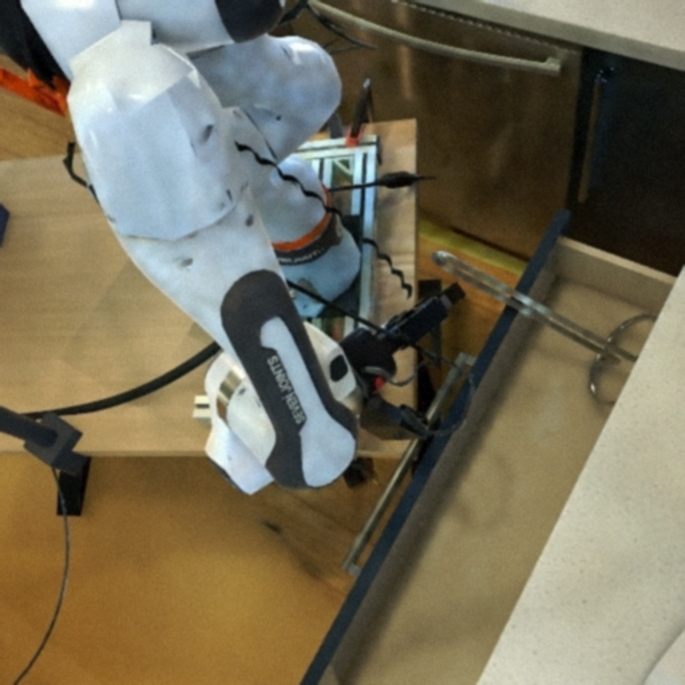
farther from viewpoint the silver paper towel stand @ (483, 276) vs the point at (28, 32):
The silver paper towel stand @ (483, 276)
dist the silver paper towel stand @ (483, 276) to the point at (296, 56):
34.3 centimetres
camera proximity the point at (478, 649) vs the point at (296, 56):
The point at (296, 56)
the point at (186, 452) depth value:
111.9 centimetres
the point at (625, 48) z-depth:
102.0 centimetres
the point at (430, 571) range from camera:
95.8 centimetres
